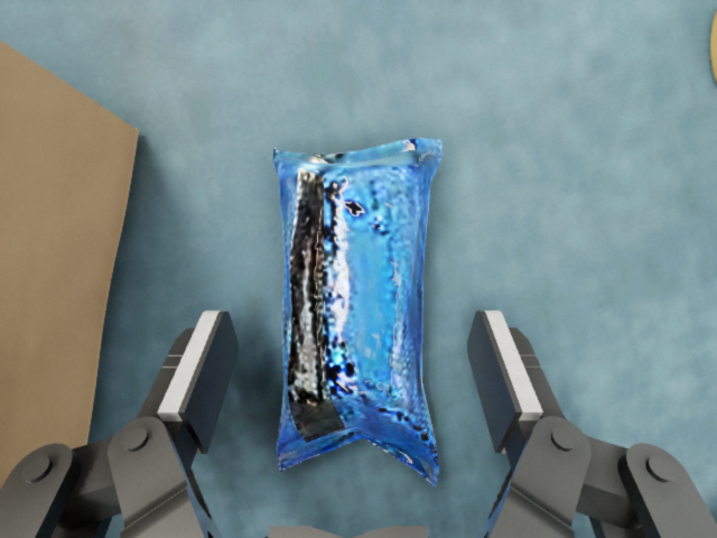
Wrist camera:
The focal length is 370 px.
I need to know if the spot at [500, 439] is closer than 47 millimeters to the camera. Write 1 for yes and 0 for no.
0

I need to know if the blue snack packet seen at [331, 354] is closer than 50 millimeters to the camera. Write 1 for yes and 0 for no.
0

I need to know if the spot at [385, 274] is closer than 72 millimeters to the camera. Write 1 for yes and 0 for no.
0

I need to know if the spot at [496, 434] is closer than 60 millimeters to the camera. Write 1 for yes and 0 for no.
0

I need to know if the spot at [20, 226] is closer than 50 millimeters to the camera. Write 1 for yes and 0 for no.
0

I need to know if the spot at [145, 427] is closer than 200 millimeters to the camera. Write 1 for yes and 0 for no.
1

